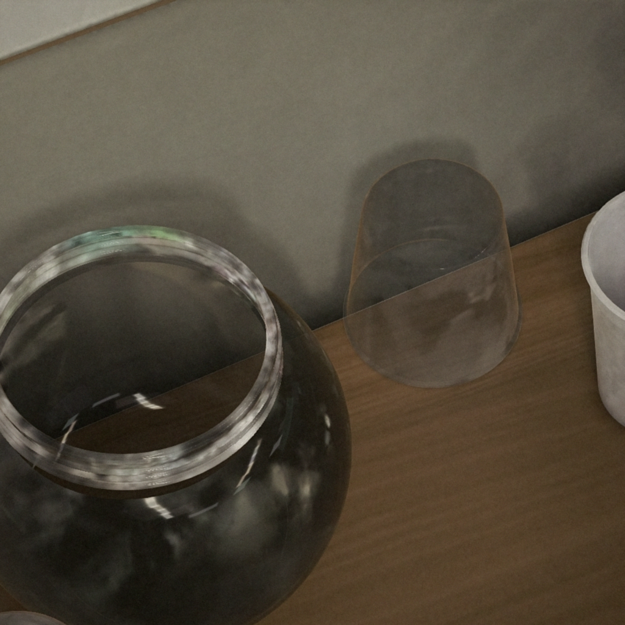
In camera coordinates, the clear container at pixel column 437, row 224 has a depth of 1097 mm.
The straight-line distance between the clear container at pixel column 437, row 224 and the spot at column 189, row 16 is 167 mm.
Of the spot at column 522, row 172 and the spot at column 189, row 16, the one nearer the lens is the spot at column 189, row 16.
From where the picture was taken, the spot at column 582, row 589 is about 1089 mm away.
A string stretched from the spot at column 545, row 343 to the spot at column 346, row 520 would measure 136 mm.
Relative to the camera, the spot at column 545, row 343 sits at a depth of 1160 mm.
